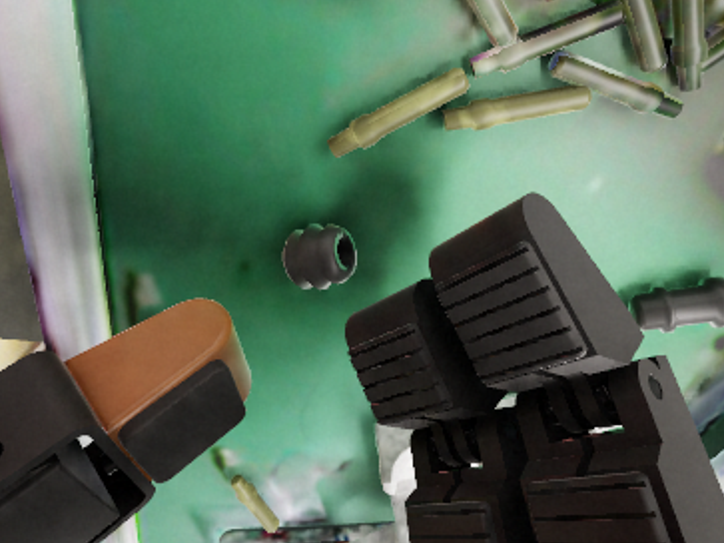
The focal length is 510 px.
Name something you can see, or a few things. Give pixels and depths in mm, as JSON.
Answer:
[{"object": "ribbed rubber bushing", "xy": [328, 264], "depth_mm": 117}, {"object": "olive pin", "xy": [507, 112], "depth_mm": 107}]

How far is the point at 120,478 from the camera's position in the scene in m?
0.111

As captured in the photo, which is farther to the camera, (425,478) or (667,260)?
(667,260)

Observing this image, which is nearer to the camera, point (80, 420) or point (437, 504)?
point (80, 420)

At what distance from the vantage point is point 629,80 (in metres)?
0.106

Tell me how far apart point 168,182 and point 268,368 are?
0.065 m

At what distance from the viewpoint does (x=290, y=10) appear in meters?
0.099

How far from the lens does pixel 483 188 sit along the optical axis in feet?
0.411

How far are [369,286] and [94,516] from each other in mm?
78

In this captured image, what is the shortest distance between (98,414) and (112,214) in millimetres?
54

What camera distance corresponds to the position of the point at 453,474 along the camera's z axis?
0.110m

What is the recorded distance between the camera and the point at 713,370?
0.168 meters

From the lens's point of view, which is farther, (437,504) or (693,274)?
(693,274)

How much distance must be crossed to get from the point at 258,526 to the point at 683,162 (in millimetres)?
192

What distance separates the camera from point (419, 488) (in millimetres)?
115

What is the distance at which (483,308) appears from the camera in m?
0.089

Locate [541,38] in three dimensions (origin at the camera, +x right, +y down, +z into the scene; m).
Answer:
(0.037, -0.048, 0.100)

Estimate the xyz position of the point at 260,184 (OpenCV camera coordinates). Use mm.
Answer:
(-25, -21, 122)
